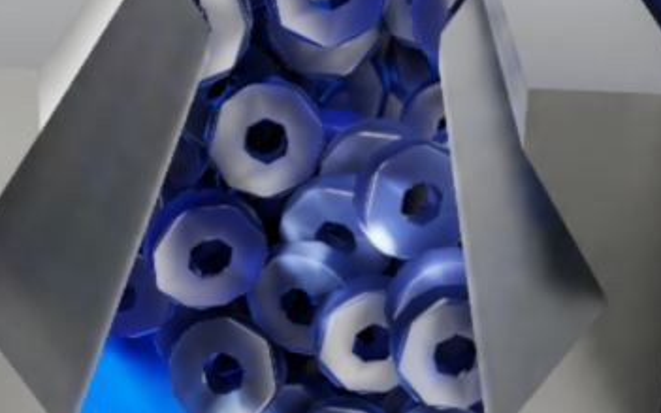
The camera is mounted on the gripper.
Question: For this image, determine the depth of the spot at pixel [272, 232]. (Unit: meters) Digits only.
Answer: 0.190

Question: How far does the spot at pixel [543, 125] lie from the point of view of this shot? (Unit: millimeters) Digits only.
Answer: 62

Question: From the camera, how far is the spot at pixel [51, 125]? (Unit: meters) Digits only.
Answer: 0.085

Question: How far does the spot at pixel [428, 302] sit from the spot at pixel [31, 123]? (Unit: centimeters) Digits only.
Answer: 10.9

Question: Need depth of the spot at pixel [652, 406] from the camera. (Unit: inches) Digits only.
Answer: 2.6

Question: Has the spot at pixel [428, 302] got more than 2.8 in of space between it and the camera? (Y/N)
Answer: Y

